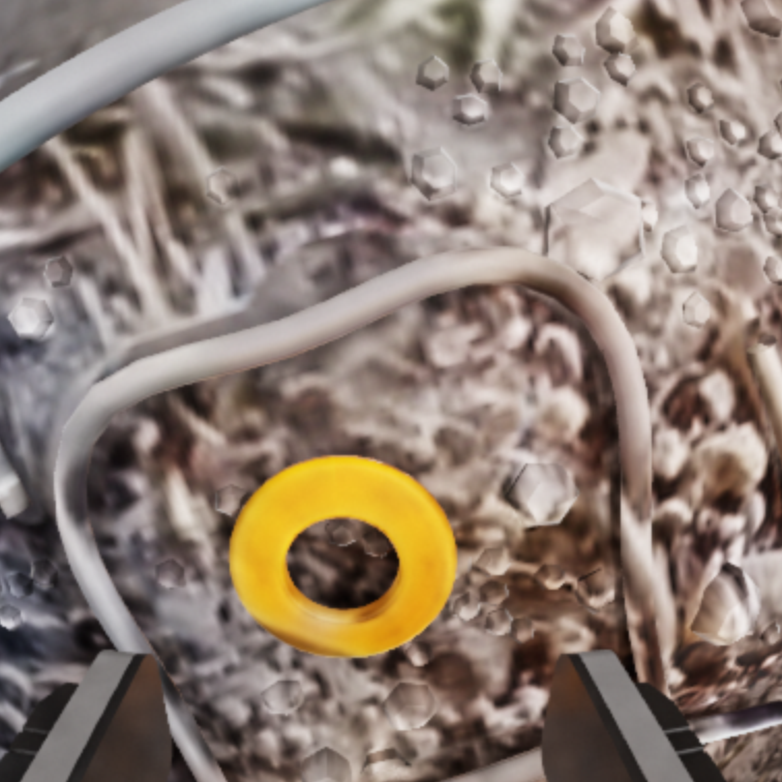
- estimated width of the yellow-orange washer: 4.0 cm
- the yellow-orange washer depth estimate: 10.6 cm
